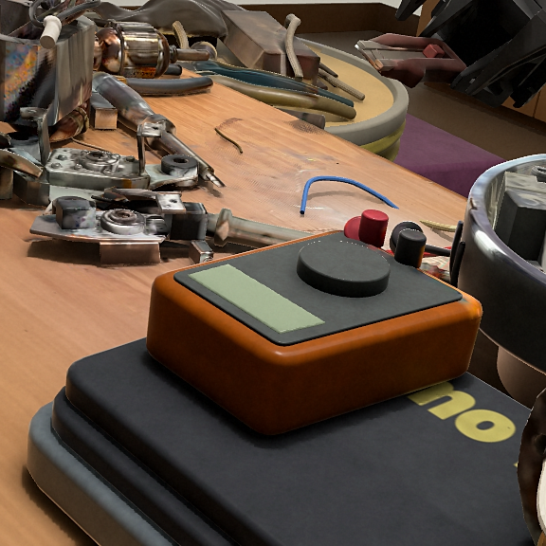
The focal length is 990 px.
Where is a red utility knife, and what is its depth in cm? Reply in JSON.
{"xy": [417, 67], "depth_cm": 59.5}
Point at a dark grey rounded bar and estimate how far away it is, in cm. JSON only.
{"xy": [201, 81], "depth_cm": 60.7}
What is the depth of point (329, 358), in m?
0.244
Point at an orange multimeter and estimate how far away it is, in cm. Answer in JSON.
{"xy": [297, 303], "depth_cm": 25.9}
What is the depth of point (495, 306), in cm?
30.7
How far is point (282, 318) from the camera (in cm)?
24.8
